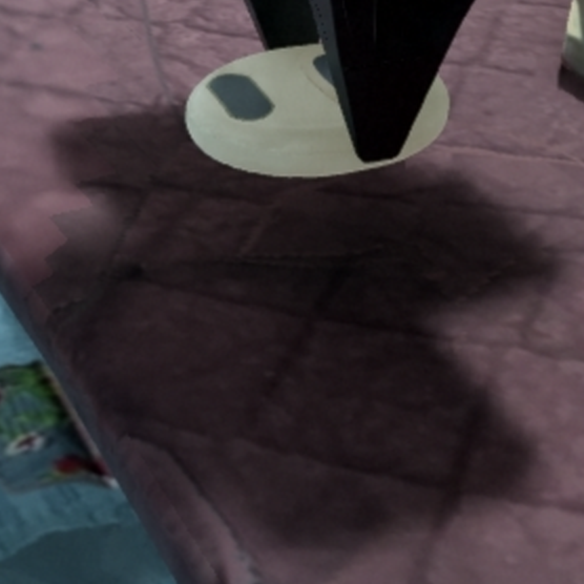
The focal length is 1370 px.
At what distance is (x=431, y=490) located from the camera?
0.300 m

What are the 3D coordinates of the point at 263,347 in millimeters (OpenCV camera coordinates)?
(-7, 14, 342)

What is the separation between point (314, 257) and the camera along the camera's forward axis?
0.378 m

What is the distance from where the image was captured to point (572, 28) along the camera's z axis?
46.2cm

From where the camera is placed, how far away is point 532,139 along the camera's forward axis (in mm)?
436

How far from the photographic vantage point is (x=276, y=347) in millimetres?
342

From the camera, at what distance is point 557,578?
278 millimetres

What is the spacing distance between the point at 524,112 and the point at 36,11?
7.18 inches

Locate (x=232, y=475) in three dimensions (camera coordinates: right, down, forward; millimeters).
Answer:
(-13, 40, 302)

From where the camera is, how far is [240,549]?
283mm

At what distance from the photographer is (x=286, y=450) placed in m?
0.310

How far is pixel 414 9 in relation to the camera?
1.054 feet

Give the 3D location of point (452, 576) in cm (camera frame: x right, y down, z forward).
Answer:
(3.2, 5.6, 27.8)
